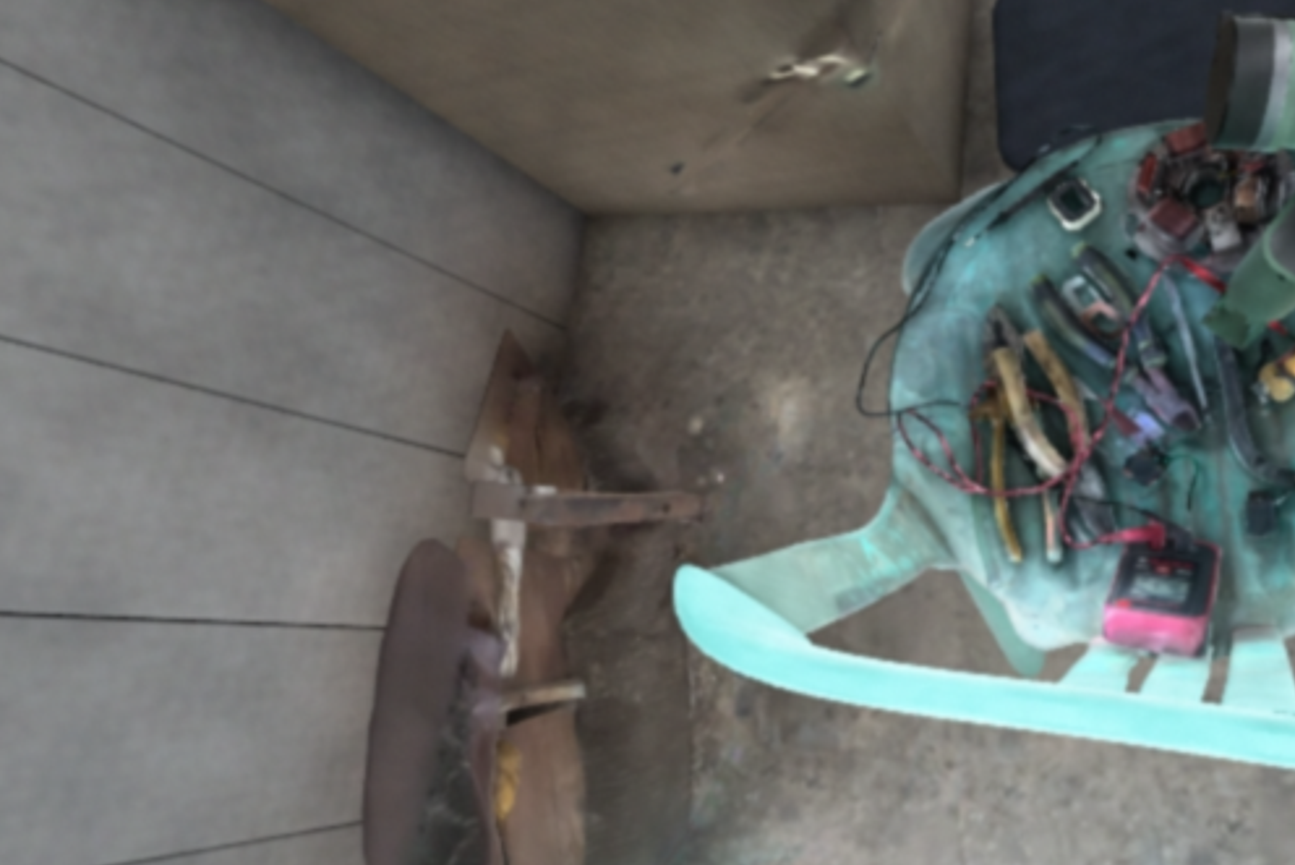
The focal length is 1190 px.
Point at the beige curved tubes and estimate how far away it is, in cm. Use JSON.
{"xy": [1009, 398], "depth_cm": 89.5}
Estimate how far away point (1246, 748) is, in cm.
41.9
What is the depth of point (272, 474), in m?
1.121
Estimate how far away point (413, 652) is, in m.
1.186
